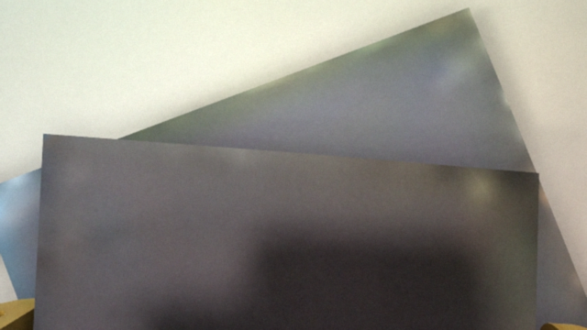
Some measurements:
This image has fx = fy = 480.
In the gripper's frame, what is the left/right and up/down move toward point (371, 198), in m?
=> 0.014 metres right, then 0.028 metres up.
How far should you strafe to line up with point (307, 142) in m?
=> 0.002 metres right.
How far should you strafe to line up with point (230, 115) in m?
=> 0.015 metres left.
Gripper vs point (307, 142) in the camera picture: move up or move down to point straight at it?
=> Up.
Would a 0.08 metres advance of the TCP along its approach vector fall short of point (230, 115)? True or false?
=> False.
